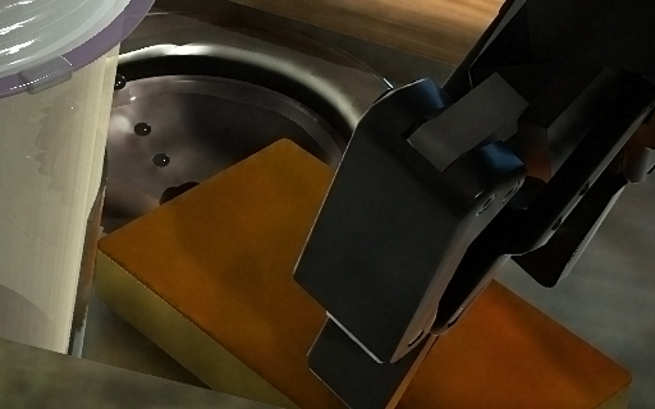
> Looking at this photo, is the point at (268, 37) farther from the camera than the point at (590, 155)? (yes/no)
Yes.
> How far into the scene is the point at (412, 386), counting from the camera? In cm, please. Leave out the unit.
58.9
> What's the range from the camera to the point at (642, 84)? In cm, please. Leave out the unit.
50.6
